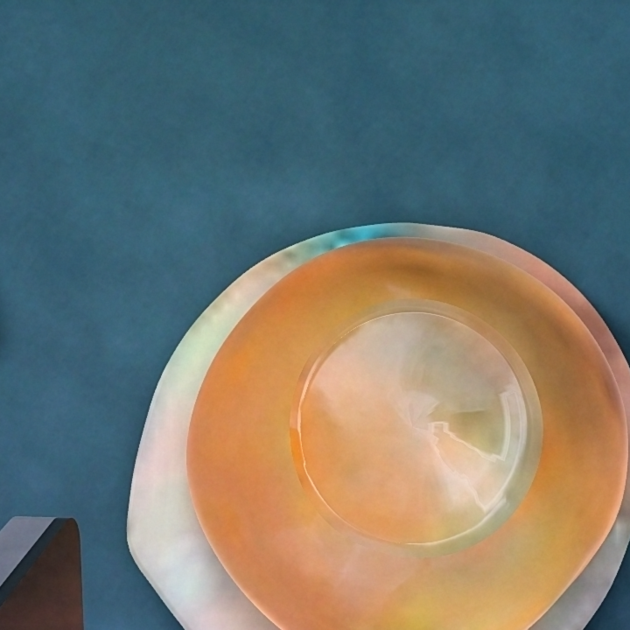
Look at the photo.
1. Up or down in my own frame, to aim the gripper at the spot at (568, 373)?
up
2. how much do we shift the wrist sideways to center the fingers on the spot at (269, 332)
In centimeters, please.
left by 2.2 centimeters
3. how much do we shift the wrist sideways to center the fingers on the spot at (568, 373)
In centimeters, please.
right by 2.1 centimeters
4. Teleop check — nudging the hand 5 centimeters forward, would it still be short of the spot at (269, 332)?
no
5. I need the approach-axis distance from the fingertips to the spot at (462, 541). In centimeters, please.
roughly 0.8 centimeters
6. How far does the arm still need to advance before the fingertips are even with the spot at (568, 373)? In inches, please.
roughly 1.0 inches
